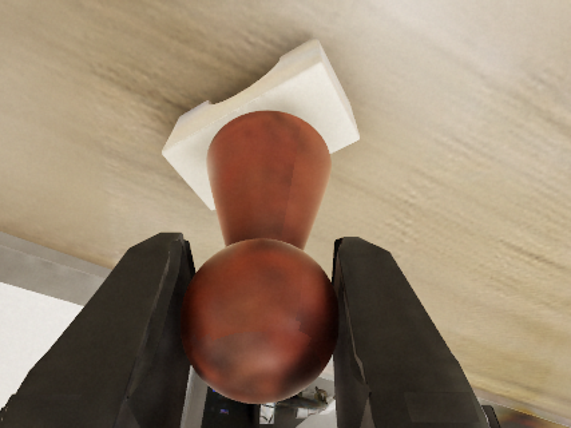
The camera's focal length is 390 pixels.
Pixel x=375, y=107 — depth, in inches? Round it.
Roughly 6 in from the viewpoint.
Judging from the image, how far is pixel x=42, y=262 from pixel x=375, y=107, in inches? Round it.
Looks like 7 in.
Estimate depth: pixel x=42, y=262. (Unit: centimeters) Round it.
That's 21 cm.
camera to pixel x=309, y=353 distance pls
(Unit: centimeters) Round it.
I'd say 7 cm.
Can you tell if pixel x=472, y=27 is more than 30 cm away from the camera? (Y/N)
N
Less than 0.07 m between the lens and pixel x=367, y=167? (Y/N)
N
